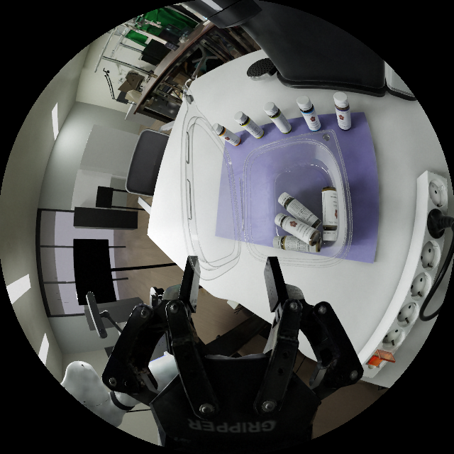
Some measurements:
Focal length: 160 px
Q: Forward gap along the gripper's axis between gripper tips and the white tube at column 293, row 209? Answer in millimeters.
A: About 115 mm
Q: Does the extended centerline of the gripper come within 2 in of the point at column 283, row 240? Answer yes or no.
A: No
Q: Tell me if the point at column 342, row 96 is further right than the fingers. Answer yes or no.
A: Yes
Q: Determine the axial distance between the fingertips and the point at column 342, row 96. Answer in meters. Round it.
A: About 0.12 m
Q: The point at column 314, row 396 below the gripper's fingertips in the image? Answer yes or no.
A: Yes
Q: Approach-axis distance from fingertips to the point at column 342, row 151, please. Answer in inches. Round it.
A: About 6 in
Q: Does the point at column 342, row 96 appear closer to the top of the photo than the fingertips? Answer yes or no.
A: Yes
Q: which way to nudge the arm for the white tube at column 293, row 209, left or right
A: Right
